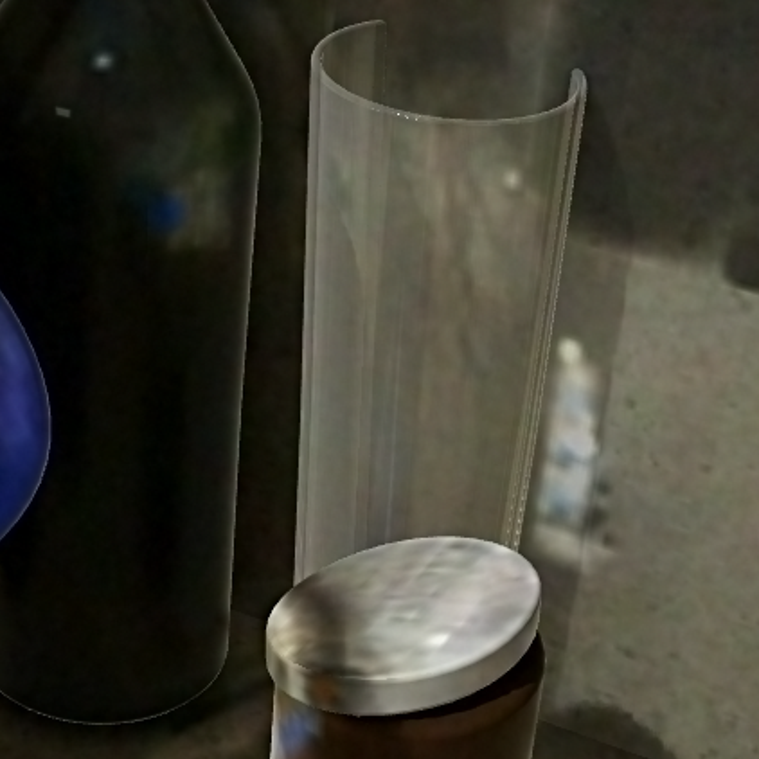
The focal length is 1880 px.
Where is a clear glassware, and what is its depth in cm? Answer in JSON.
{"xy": [416, 304], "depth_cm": 44.6}
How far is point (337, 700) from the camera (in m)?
0.416
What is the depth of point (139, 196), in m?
0.439
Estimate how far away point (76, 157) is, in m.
0.432
